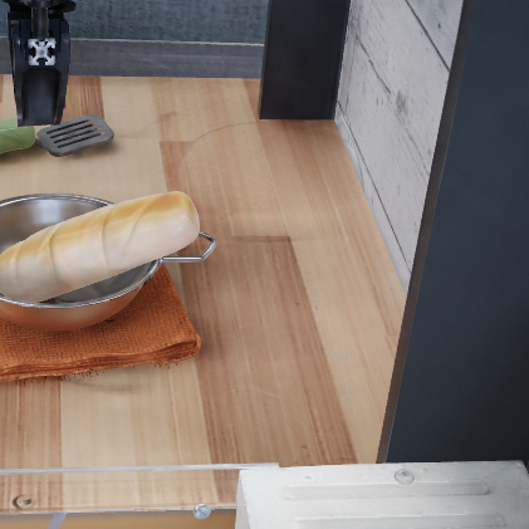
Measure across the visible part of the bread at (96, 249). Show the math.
Real size ≈ 3.1 cm
Edges: (84, 213), (107, 278)
Size in pixels = √((107 - 84)² + (278 - 213)²) = 69 px
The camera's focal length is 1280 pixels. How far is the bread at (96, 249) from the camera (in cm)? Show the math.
Distance = focal length × real size / size in pixels = 1280 × 3.1 / 69 = 57.5 cm
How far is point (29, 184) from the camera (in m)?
0.68
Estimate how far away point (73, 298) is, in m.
0.59
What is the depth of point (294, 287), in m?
0.62
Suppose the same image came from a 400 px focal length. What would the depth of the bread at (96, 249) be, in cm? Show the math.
Distance = focal length × real size / size in pixels = 400 × 3.1 / 69 = 18.0 cm
